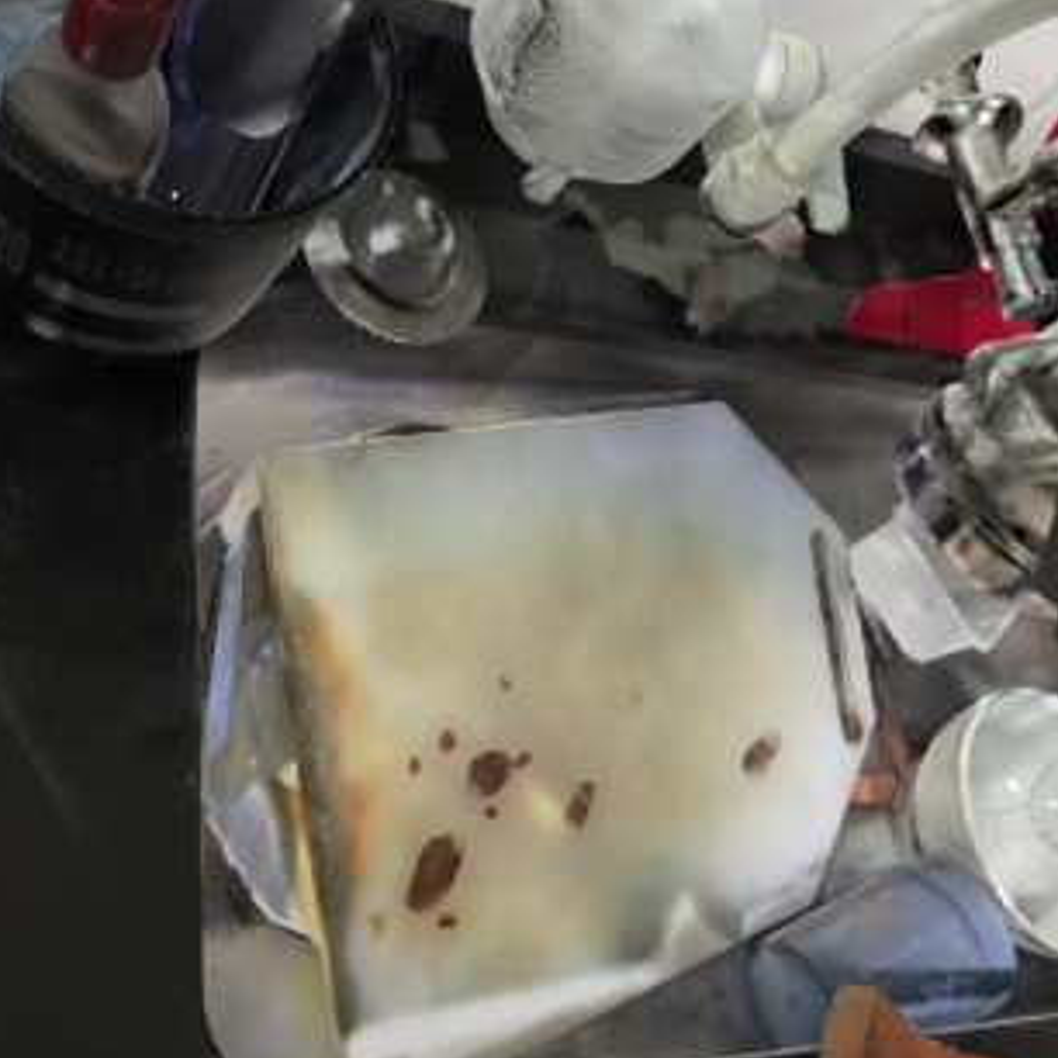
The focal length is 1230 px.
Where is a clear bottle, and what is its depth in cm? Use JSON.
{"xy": [292, 19], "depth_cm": 43.2}
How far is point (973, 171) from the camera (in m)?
0.581
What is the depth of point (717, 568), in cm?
65.4
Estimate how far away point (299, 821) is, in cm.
52.9
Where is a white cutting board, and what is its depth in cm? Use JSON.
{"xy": [613, 651], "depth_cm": 60.5}
